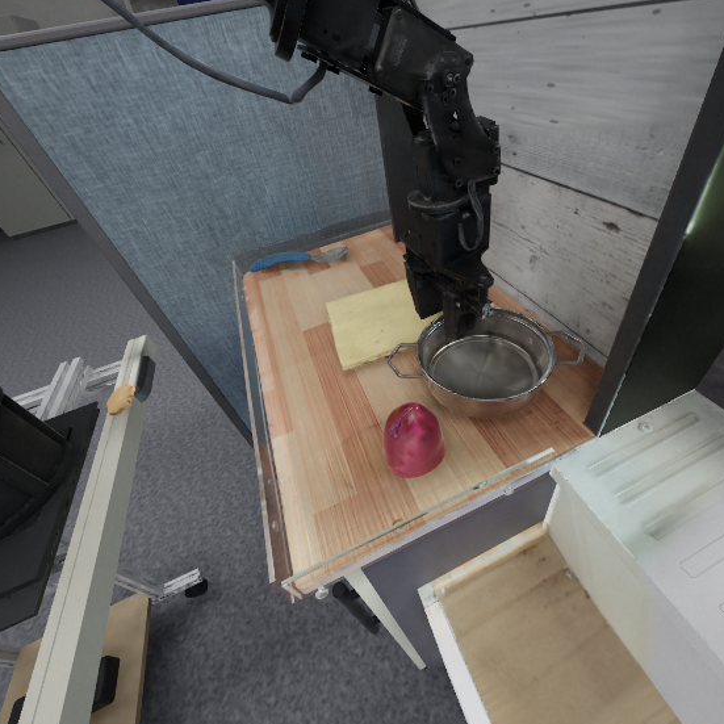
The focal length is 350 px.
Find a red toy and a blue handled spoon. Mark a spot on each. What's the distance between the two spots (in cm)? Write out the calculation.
Red toy: pixel (402, 453), depth ~ 21.4 cm
Blue handled spoon: pixel (337, 255), depth ~ 46.7 cm
Offset across the image ~ 20.1 cm
Depth offset = 46.7 - 21.4 = 25.3 cm
Straight-line distance = sqrt(offset across the image**2 + depth offset**2) = sqrt(20.1**2 + 25.3**2) = 32.3 cm
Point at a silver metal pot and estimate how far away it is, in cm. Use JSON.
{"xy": [501, 372], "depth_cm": 27.9}
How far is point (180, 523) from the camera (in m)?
0.858
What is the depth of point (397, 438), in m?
0.213
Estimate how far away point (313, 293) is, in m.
0.411
